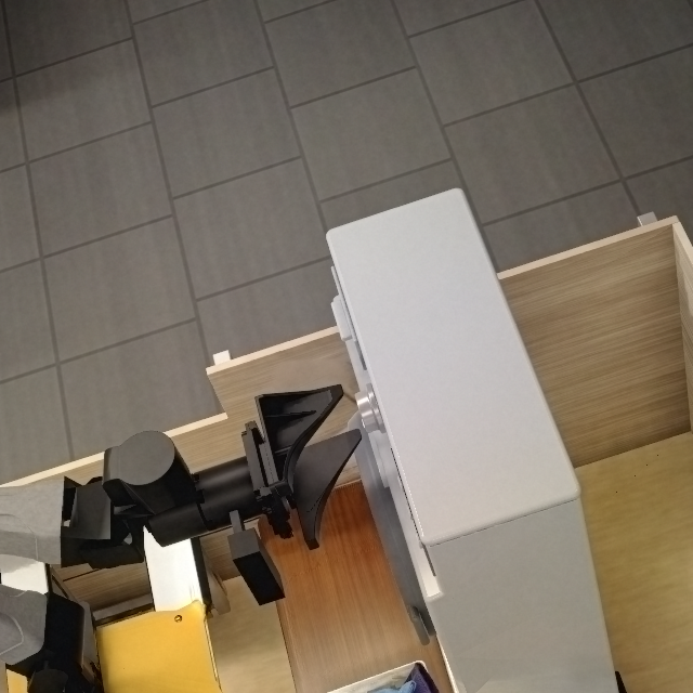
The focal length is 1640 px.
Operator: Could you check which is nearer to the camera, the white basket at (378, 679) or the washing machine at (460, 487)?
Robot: The washing machine is closer.
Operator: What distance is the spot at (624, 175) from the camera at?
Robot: Its depth is about 11.0 feet.
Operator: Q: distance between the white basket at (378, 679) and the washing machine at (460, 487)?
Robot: Looks like 1.5 feet.
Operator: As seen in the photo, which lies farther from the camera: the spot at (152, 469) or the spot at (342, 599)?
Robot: The more distant is the spot at (342, 599).
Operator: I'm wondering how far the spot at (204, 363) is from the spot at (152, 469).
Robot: Estimated: 6.1 feet.
